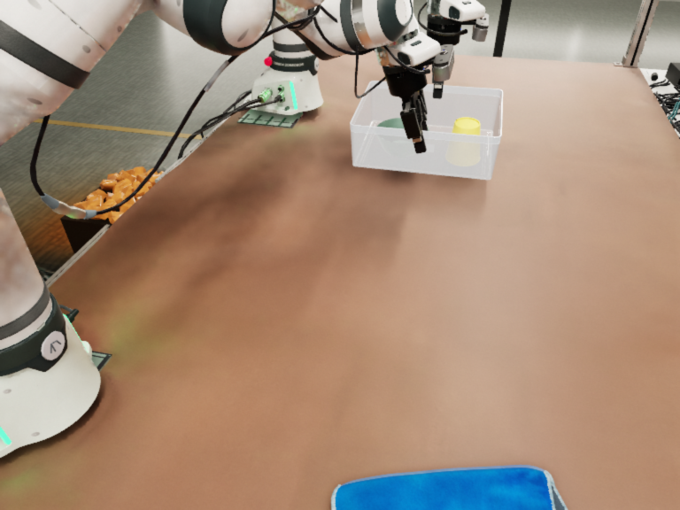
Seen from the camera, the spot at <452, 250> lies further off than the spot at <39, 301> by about 15.5 inches.
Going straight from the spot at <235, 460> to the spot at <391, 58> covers 28.3 inches.
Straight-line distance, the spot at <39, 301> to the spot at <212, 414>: 10.0 inches.
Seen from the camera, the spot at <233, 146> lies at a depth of 52.4 inches.
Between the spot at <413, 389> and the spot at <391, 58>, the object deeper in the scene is the spot at <391, 58>.
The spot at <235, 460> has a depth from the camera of 24.8 inches.
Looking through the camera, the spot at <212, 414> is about 26.9 inches away.
